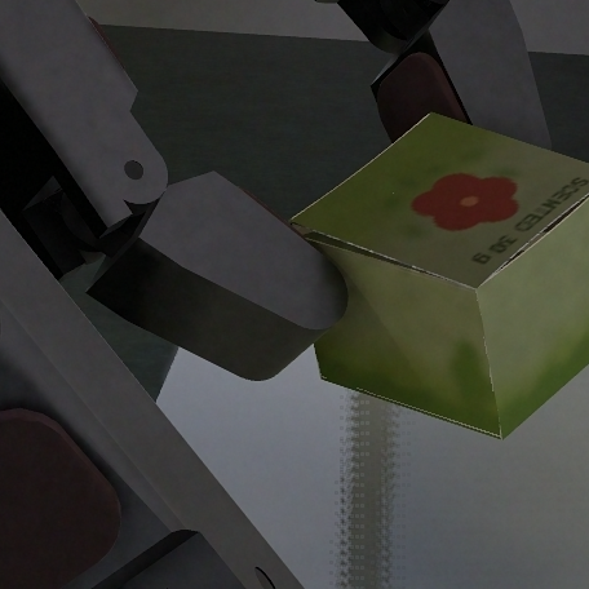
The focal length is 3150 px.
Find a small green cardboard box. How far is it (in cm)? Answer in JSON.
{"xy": [429, 227], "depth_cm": 75.0}
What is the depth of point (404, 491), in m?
0.869
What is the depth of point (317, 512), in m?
0.849
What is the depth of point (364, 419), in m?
0.930
